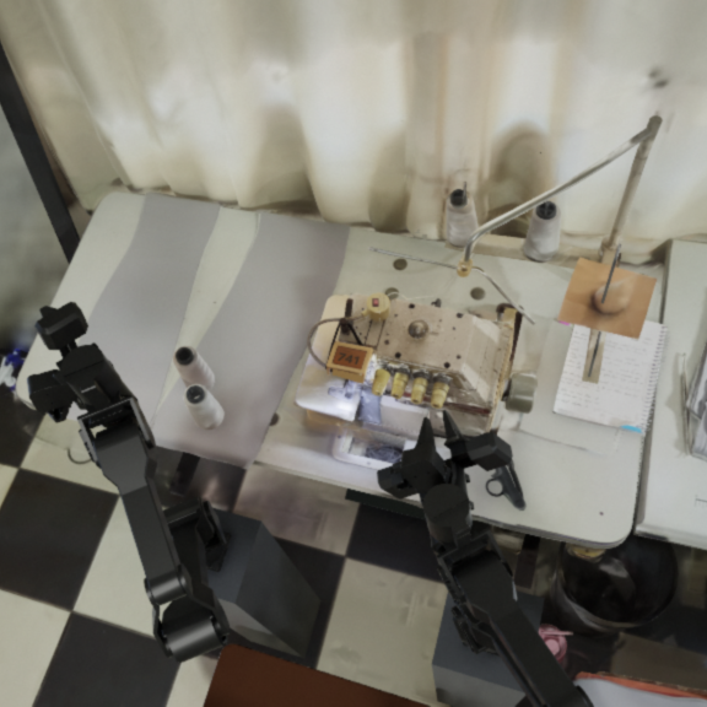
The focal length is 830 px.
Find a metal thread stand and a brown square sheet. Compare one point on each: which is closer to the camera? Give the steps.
Metal thread stand: pixel (494, 247), depth ≈ 139.4 cm
Brown square sheet: pixel (622, 308), depth ≈ 126.3 cm
Comparison: 126.3 < 139.4
Closer to the camera: brown square sheet
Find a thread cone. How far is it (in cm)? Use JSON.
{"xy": [201, 403], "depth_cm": 139.0}
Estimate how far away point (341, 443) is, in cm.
142.2
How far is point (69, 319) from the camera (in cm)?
108.7
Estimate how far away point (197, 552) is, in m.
1.169
